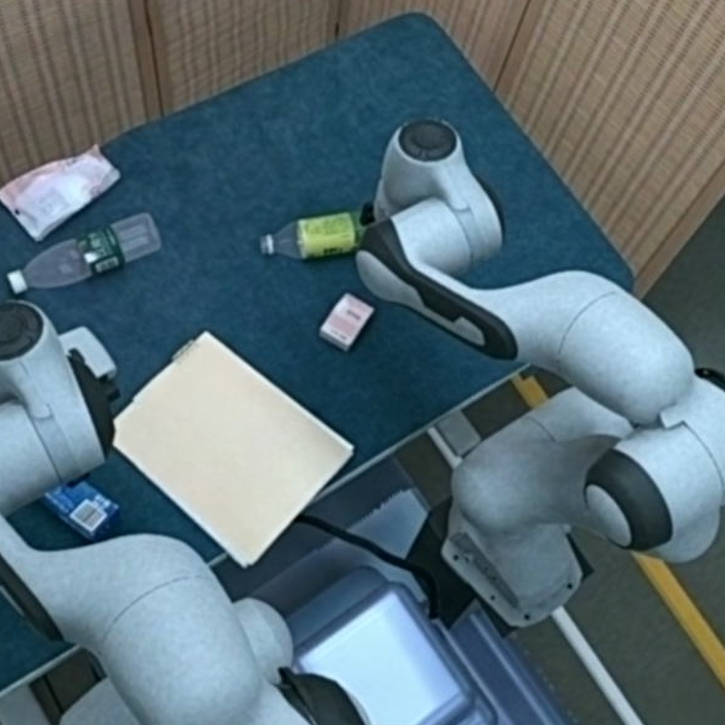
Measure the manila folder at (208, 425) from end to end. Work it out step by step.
Physical size ≈ 29.8 cm
Edges: (155, 376), (301, 509)
Size in the image = √((301 - 155)² + (509 - 376)²) = 197 px
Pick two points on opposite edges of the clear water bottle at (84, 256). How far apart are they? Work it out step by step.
Physical size ≈ 20.6 cm
Edges: (23, 279), (157, 229)
Size in the image = √((157 - 23)² + (279 - 229)²) = 143 px
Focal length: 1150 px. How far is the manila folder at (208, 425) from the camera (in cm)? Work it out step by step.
Distance from the camera = focal length × physical size / size in the image = 1150 × 29.8 / 197 = 174.0 cm
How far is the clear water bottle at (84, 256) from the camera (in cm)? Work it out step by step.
Distance from the camera = focal length × physical size / size in the image = 1150 × 20.6 / 143 = 165.7 cm
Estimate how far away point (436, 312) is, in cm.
124.6
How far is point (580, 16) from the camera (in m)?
2.047
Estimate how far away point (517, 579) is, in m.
1.625
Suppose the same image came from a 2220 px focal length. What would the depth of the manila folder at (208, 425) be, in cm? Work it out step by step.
Distance from the camera = focal length × physical size / size in the image = 2220 × 29.8 / 197 = 335.8 cm
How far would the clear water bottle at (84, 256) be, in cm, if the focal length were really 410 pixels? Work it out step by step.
Distance from the camera = focal length × physical size / size in the image = 410 × 20.6 / 143 = 59.1 cm
